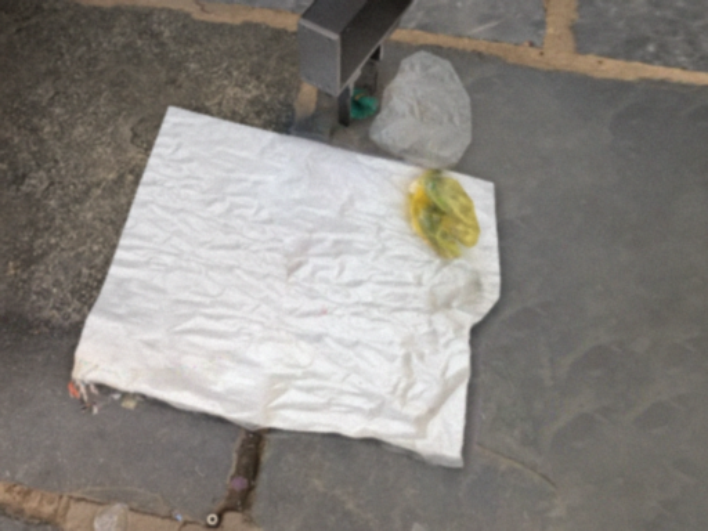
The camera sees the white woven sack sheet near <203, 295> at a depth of seven hundred millimetres.
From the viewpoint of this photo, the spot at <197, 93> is eight hundred twenty-nine millimetres away.
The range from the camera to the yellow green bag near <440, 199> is seven hundred thirty-two millimetres.
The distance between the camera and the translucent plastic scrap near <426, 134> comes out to seven hundred eighty millimetres.
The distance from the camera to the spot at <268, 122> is eight hundred twelve millimetres.
